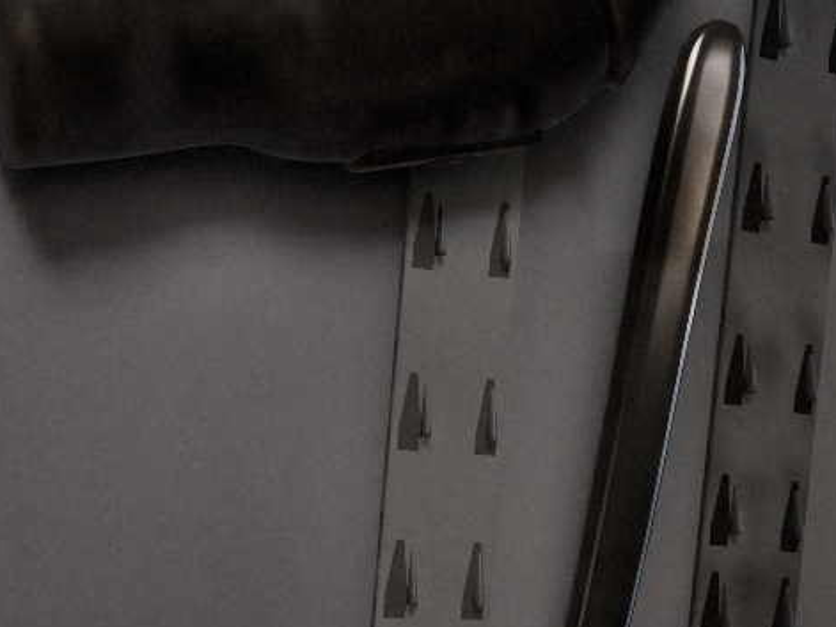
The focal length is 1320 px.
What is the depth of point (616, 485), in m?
0.206
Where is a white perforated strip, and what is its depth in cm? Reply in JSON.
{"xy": [467, 416], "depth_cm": 20.2}
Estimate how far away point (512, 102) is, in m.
0.182
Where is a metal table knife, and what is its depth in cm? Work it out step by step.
Position in the image: (659, 256)
Edges: (619, 324), (690, 339)
Span in the image = sqrt((690 - 619)^2 + (339 - 324)^2) = 73 px
Actual span: about 1.2 cm
Depth = focal length * actual span / span in the image = 1320 * 1.2 / 73 = 21.7 cm
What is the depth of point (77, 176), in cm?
18.6
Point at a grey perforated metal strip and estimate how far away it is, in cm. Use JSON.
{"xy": [748, 507], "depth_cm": 21.8}
